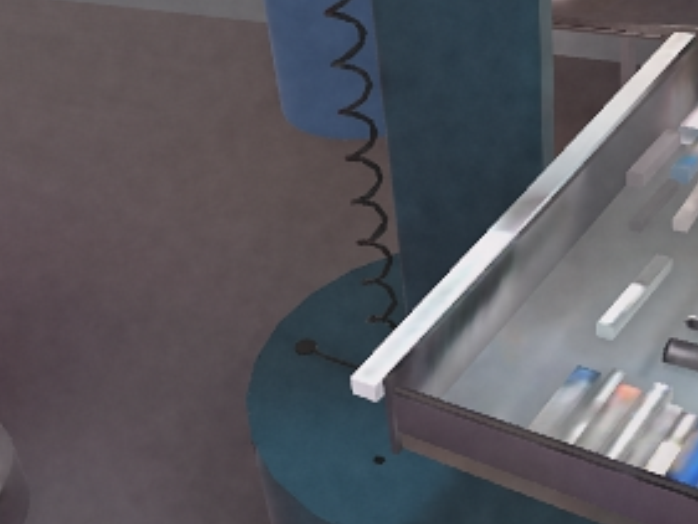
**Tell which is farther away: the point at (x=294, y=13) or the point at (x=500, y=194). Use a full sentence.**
Out of the point at (x=294, y=13) and the point at (x=500, y=194), the one further from the camera is the point at (x=294, y=13).

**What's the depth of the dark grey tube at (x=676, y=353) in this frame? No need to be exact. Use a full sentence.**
The depth of the dark grey tube at (x=676, y=353) is 82 cm.

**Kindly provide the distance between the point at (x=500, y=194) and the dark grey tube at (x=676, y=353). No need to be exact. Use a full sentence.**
The point at (x=500, y=194) and the dark grey tube at (x=676, y=353) are 29 cm apart.

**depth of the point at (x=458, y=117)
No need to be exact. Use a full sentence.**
The point at (x=458, y=117) lies at roughly 102 cm from the camera.

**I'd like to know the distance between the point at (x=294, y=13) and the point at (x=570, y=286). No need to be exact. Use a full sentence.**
Measured point to point, the point at (x=294, y=13) and the point at (x=570, y=286) are 146 cm apart.

